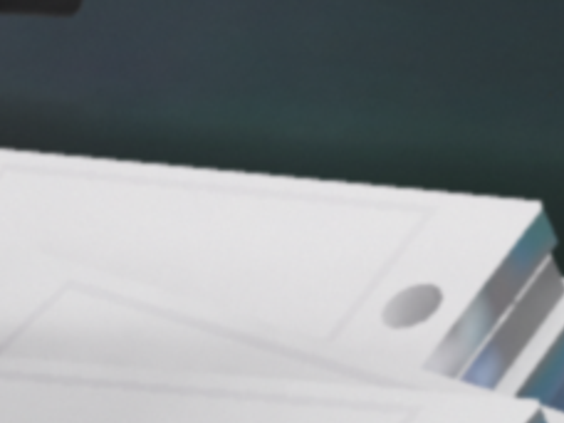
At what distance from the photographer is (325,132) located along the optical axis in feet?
2.124

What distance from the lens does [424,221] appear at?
1.608 ft

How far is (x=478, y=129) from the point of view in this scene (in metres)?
0.631

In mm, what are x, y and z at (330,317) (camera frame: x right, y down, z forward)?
(6, 13, 482)

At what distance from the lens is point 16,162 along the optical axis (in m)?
0.539

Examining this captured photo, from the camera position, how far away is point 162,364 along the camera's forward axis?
477 millimetres

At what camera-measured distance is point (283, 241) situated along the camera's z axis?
0.499m

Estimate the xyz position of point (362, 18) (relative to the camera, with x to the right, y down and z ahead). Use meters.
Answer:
(0.014, -0.033, 0.671)

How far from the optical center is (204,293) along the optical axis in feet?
1.629

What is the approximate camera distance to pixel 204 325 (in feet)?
1.576

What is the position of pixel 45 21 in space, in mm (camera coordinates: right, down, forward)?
(-42, -34, 712)

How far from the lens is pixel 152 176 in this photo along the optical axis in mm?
523
